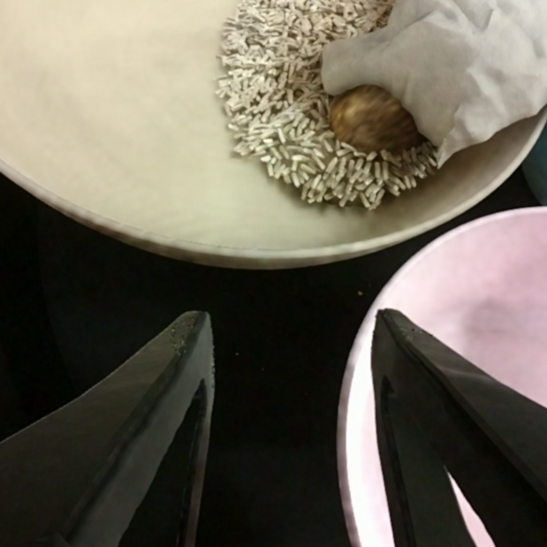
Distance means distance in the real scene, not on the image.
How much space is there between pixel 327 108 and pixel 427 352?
0.400 ft

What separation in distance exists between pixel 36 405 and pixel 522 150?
0.505 ft

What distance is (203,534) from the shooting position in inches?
5.04

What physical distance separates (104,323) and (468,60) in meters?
0.135

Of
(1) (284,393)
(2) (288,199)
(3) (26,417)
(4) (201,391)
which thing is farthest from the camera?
(2) (288,199)

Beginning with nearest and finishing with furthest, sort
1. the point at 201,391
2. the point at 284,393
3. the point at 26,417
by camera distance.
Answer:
the point at 201,391, the point at 26,417, the point at 284,393

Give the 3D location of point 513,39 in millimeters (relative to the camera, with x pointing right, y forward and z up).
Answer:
(66, 126, 64)

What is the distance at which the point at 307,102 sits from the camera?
0.166 m

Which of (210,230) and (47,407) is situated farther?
(210,230)

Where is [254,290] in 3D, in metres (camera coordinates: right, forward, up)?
(-0.006, 0.157, -0.006)

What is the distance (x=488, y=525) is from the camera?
0.143 feet

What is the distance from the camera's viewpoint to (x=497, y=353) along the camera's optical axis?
0.485ft

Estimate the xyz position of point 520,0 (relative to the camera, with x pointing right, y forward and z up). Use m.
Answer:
(0.068, 0.126, 0.075)

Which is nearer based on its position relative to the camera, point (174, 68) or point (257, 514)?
point (257, 514)

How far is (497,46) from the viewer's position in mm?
126

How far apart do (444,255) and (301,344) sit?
0.180 feet

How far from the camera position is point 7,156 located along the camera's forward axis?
0.129 metres

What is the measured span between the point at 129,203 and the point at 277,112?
6.5 centimetres

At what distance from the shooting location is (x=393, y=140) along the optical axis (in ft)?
0.499

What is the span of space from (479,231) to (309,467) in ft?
0.267

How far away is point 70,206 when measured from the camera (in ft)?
0.346

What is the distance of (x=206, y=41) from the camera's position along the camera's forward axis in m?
0.187

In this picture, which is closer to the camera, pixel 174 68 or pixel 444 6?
pixel 444 6
